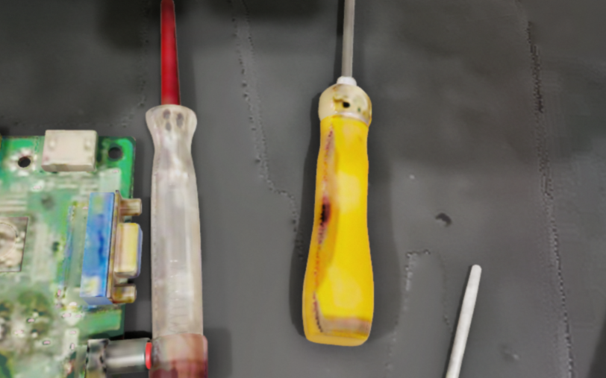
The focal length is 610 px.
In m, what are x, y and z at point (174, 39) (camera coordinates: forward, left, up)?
(0.201, 0.042, 0.049)

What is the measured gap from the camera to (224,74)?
0.207m

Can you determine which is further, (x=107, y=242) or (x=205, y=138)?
(x=205, y=138)

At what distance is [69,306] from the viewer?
6.72 inches

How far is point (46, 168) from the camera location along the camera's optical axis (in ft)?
0.600

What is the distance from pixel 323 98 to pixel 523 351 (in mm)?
98

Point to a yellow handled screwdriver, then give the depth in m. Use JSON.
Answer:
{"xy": [344, 278], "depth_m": 0.164}

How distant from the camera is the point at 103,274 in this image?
0.164 meters

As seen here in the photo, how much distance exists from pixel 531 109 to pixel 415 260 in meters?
0.072

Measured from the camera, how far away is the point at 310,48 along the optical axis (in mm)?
214

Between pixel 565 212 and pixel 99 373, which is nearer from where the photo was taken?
pixel 99 373

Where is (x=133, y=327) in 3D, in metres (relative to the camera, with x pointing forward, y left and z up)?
(0.174, 0.047, -0.039)

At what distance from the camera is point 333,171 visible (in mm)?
178

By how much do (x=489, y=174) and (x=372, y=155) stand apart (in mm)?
40

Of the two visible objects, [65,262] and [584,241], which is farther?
[584,241]

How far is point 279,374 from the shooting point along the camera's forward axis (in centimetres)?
17.3

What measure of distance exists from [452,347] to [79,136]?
12.6 cm

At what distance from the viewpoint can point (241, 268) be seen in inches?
7.19
